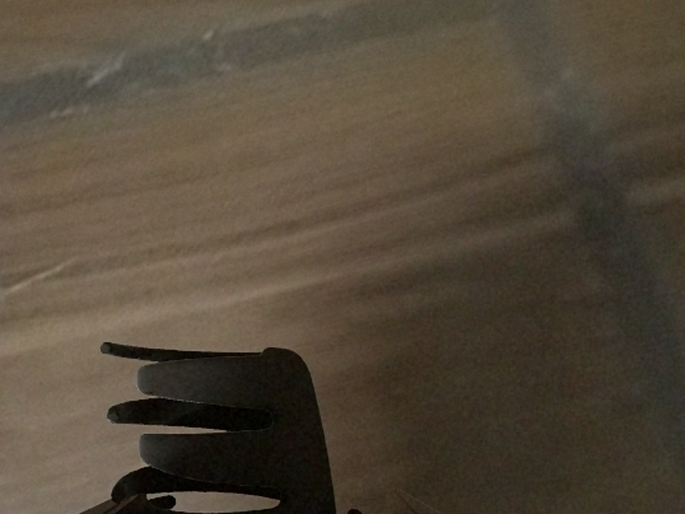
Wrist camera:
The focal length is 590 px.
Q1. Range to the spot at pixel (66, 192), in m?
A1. Approximately 0.198 m.

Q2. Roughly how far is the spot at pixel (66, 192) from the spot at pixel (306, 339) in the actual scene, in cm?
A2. They're about 9.7 cm apart.

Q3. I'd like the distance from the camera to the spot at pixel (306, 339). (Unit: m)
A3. About 0.192 m from the camera.

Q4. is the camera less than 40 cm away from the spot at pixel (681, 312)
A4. yes

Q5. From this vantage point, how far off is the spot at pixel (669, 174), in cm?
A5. That's 22.0 cm.

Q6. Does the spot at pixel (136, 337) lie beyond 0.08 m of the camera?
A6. yes

